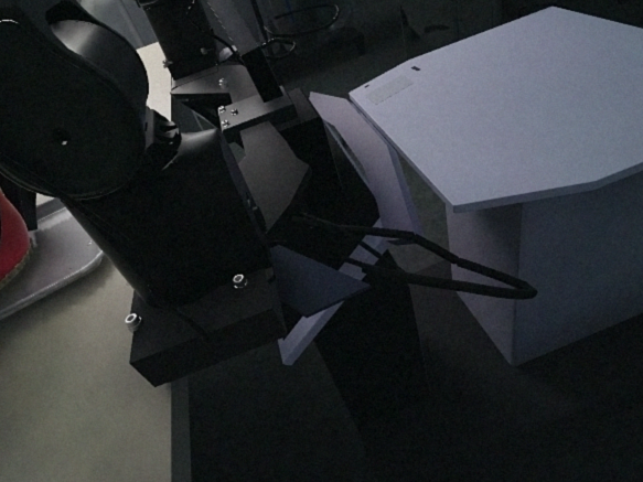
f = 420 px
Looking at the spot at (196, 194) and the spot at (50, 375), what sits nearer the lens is the spot at (196, 194).
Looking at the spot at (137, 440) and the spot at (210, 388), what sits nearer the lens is the spot at (137, 440).
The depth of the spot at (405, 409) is thirty-three inches.
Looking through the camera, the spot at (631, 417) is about thirty-three inches away.
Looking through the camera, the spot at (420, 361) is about thirty inches away.
